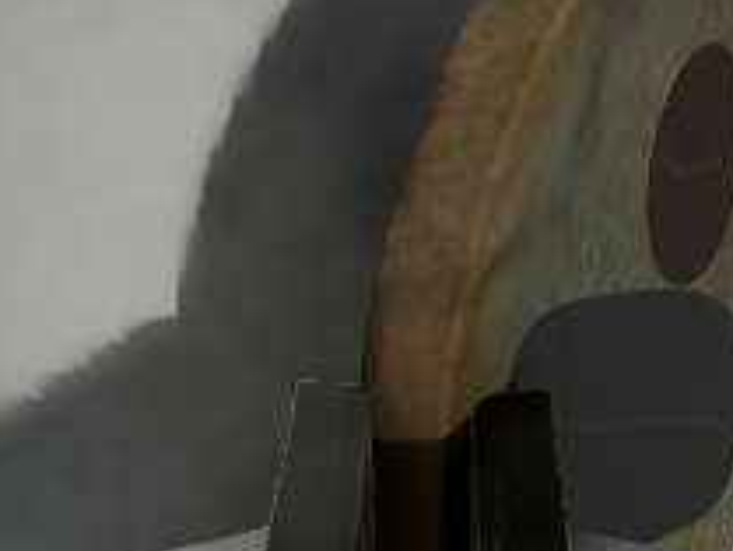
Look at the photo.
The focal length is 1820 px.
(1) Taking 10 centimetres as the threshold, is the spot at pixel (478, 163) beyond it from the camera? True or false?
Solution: true
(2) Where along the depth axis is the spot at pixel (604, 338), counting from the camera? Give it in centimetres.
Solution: Estimated at 18.6 centimetres.
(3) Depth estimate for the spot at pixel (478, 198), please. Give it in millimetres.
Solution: Around 159 millimetres.
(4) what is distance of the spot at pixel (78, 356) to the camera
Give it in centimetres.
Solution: It's roughly 18.8 centimetres from the lens.
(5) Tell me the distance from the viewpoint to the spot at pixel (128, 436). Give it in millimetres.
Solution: Looks like 196 millimetres.
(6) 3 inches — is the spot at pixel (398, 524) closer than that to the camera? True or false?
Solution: false
